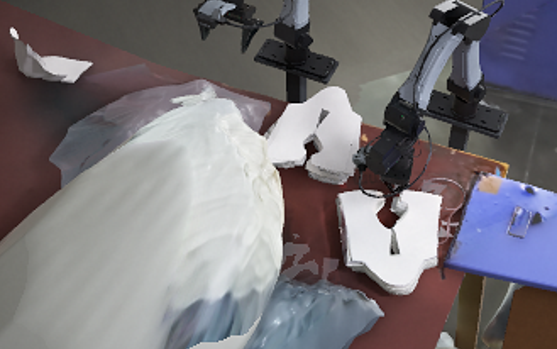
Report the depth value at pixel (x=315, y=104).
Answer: 2.49m
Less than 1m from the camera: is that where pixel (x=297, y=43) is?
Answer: no
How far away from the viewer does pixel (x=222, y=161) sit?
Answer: 2.17m
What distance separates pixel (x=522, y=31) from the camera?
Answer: 3.71m
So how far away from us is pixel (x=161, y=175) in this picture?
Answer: 2.16m
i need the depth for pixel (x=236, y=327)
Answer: 2.05m
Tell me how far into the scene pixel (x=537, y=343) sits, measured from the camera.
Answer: 2.11m
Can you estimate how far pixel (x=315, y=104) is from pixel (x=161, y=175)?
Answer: 0.51m
